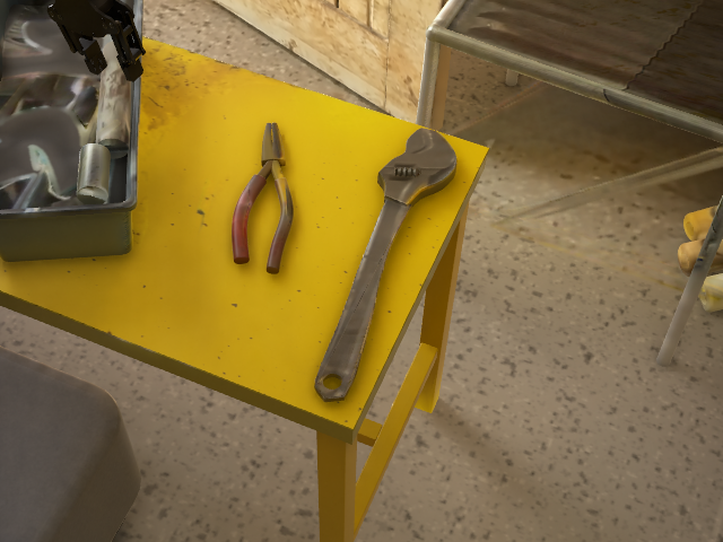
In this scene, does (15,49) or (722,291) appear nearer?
(15,49)

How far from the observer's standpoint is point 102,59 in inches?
43.10

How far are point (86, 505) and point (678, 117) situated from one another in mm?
869

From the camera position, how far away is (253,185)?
3.855 ft

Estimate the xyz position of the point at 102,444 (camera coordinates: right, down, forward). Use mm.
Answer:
(-316, 211, 1357)

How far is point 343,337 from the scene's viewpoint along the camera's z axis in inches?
42.15

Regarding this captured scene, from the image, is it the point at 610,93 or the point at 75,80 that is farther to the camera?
the point at 610,93

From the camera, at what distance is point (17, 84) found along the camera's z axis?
3.869 ft

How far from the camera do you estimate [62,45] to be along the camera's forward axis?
3.983 ft

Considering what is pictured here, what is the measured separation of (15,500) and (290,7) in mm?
1065

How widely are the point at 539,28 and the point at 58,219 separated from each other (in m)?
0.729

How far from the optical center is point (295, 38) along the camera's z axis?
6.784 feet

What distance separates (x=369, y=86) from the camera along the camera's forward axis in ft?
6.549

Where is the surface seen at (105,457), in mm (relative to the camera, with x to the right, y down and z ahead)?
(-313, 229, 1363)

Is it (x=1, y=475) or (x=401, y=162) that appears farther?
(x=1, y=475)

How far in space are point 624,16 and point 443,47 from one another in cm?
37.2

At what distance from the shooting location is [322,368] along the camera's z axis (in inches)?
41.38

